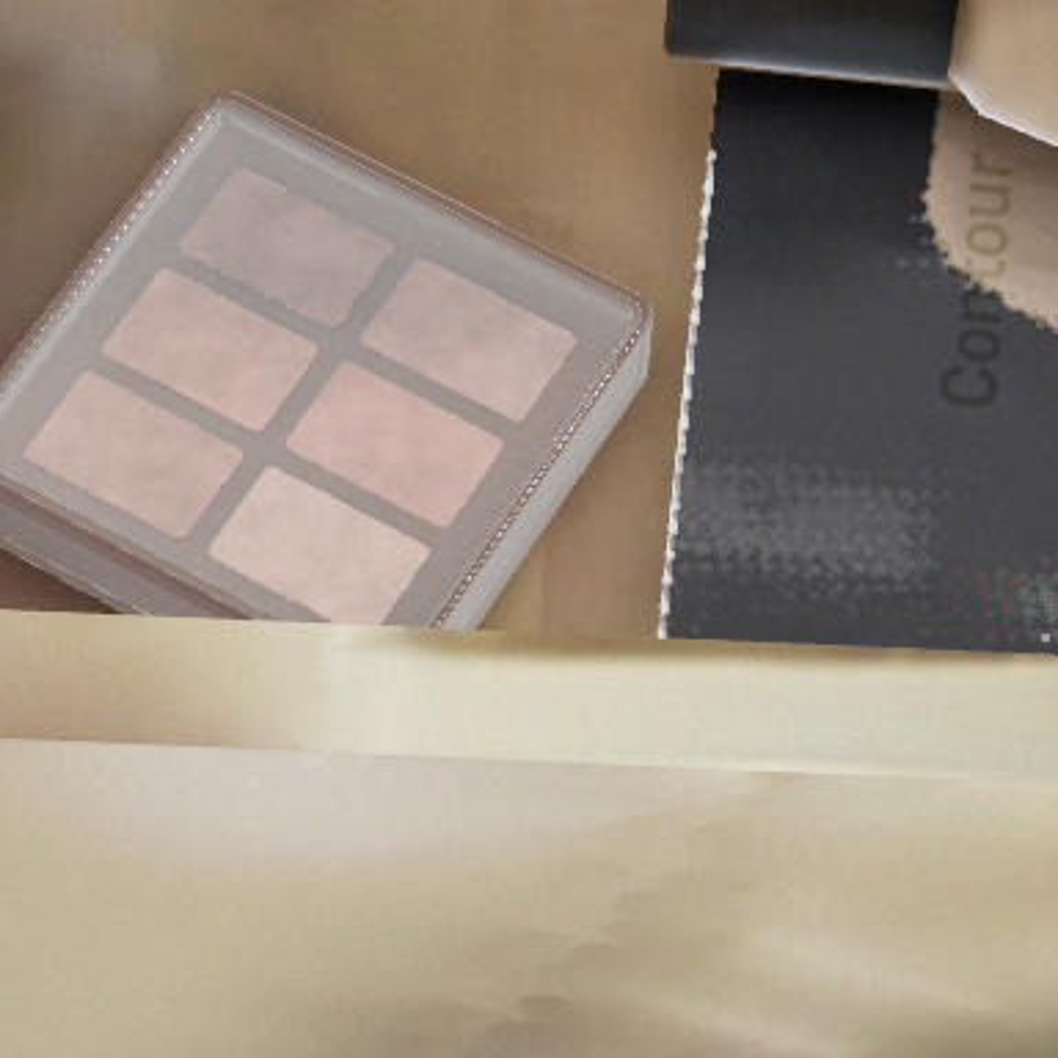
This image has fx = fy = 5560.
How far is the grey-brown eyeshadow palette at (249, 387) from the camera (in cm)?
61.1
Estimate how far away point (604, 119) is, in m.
0.63
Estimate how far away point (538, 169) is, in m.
0.63
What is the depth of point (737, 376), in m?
0.59
